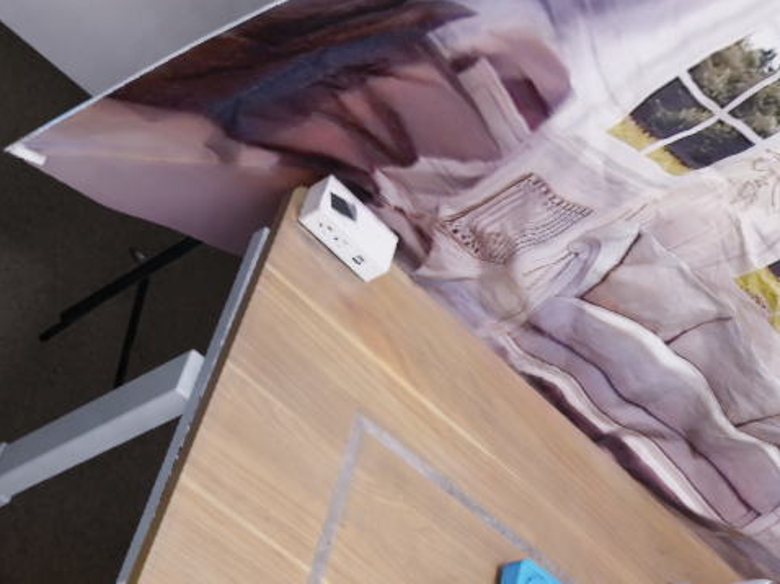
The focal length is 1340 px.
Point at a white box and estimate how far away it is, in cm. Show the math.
Pixel: (367, 256)
Edges: (308, 191), (388, 268)
Apparent span = sqrt((388 - 308)**2 + (268 - 191)**2) = 111 px
Actual span ~ 15.2 cm
Depth = focal length * actual span / apparent span = 1340 * 15.2 / 111 = 183.5 cm
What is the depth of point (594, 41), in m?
1.609
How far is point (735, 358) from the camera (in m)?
2.005
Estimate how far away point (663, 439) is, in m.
2.216
